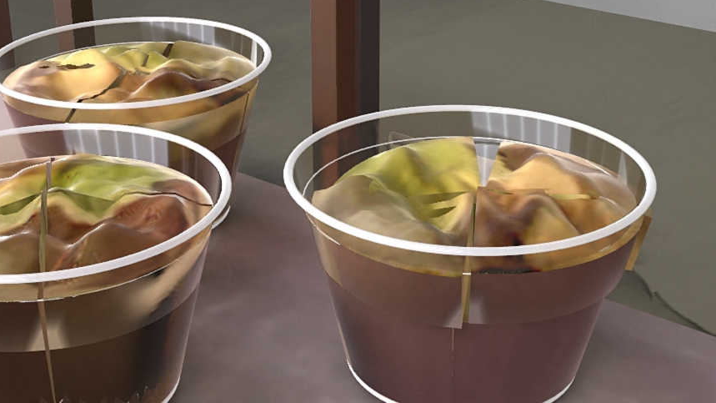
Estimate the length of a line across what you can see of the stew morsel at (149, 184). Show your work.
Physical size ≈ 6.7 cm
Edge pixels: (51, 171), (207, 192)
Size in the image = √((207 - 51)² + (192 - 171)²) = 157 px
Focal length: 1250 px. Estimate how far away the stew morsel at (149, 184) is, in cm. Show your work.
Distance from the camera = focal length · physical size / size in the image = 1250 · 6.7 / 157 = 53.3 cm
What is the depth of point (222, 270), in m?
0.607
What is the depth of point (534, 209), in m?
0.466
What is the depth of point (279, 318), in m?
0.563
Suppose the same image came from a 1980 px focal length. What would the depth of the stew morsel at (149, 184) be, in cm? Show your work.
Distance from the camera = focal length · physical size / size in the image = 1980 · 6.7 / 157 = 84.5 cm
